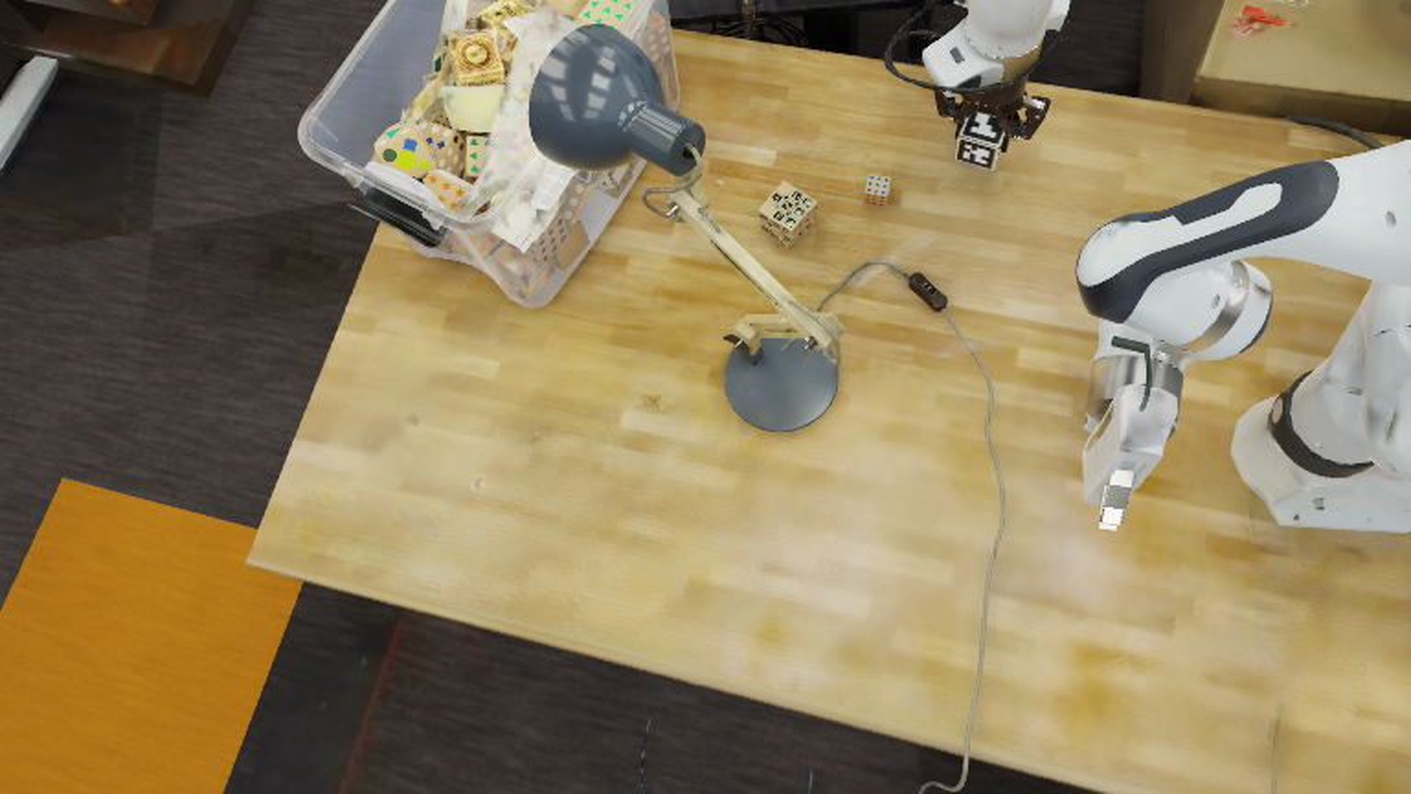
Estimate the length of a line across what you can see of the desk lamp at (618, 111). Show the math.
Actual size ≈ 13.3 cm
Endpoints: (608, 170), (631, 40)
Size in pixels = sqrt((631 - 608)^2 + (170 - 40)^2) = 132 px
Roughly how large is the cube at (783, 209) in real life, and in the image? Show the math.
Actual size ≈ 7.4 cm
Endpoints: (768, 196), (808, 232)
Size in pixels = sqrt((808 - 768)^2 + (232 - 196)^2) = 54 px
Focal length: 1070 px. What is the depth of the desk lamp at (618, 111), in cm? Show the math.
Distance from the camera = focal length * actual size / size in pixels = 1070 * 13.3 / 132 = 107.8 cm
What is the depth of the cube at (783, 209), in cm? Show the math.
Distance from the camera = focal length * actual size / size in pixels = 1070 * 7.4 / 54 = 146.6 cm
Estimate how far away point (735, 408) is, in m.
1.390
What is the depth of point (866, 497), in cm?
133.9
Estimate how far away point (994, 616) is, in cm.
127.5
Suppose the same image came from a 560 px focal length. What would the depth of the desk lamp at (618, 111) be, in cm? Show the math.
Distance from the camera = focal length * actual size / size in pixels = 560 * 13.3 / 132 = 56.4 cm
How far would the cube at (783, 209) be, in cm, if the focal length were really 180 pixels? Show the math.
Distance from the camera = focal length * actual size / size in pixels = 180 * 7.4 / 54 = 24.7 cm
